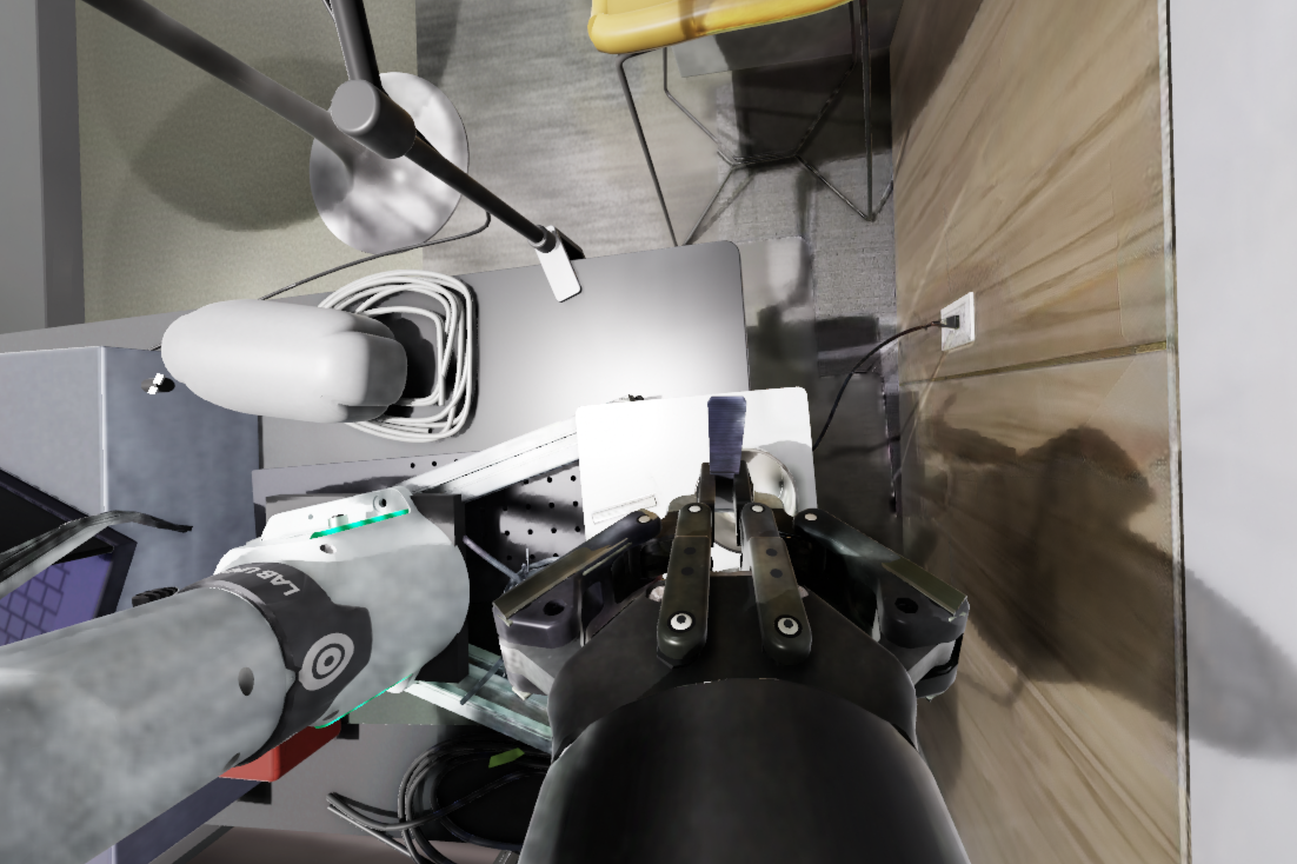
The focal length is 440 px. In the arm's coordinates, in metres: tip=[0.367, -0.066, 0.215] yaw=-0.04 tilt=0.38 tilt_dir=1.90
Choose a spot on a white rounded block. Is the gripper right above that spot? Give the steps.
White rounded block: pixel (286, 346)
Going straight down, the gripper lands at: (747, 449)
Gap right in the image ≈ -0.400 m
Gap up in the image ≈ 0.087 m
Image right, in the arm's axes = (cos(yaw), sin(yaw)) = (cos(-0.04), sin(-0.04)) = (0.999, -0.040)
Image up, in the arm's axes = (-sin(yaw), cos(yaw)) = (0.040, 0.999)
Move = gap right * image right + gap up * image up = -0.400 * (0.999, -0.040) + 0.087 * (0.040, 0.999) = (-0.396, 0.103) m
Target = tip + move = (0.367, -0.066) + (-0.396, 0.103) = (-0.029, 0.037) m
Length of the move = sqrt((-0.396)^2 + 0.103^2) = 0.409 m
Lined up (within 0.02 m)? 0.409 >= 0.02, so no
